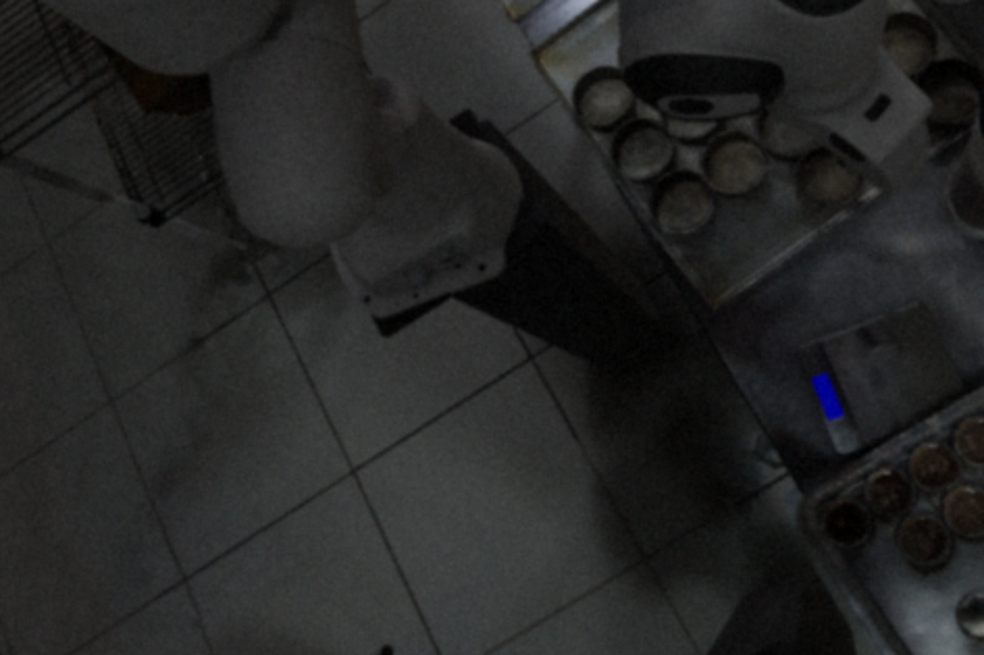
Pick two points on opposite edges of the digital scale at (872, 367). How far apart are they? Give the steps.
Real size ≈ 12.8 cm
Edge pixels: (815, 404), (948, 349)
Apparent size = √((948 − 815)² + (404 − 349)²) = 144 px
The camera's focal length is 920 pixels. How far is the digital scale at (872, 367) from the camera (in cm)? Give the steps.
Distance from the camera = focal length × real size / apparent size = 920 × 12.8 / 144 = 81.8 cm
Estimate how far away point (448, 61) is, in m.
2.09
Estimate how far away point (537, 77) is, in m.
2.02
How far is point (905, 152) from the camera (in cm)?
70.0
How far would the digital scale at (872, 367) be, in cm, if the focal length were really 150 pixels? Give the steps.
Distance from the camera = focal length × real size / apparent size = 150 × 12.8 / 144 = 13.3 cm
